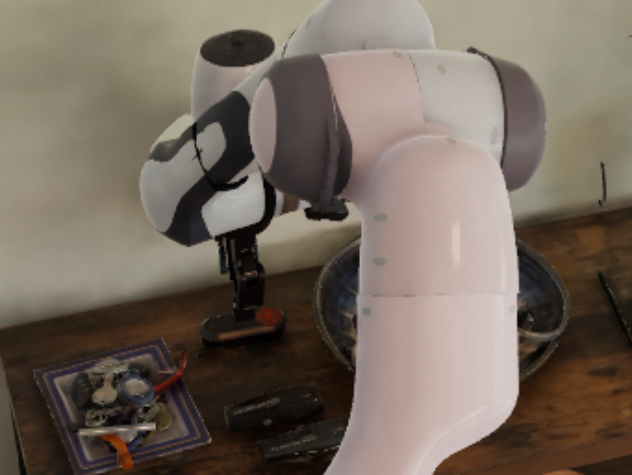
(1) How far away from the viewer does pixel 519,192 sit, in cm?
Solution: 218
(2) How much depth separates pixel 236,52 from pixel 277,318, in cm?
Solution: 32
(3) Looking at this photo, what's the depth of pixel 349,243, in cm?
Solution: 211
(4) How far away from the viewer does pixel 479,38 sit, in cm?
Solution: 202
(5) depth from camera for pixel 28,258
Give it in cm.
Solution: 204
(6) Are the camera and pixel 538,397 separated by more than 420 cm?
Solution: no
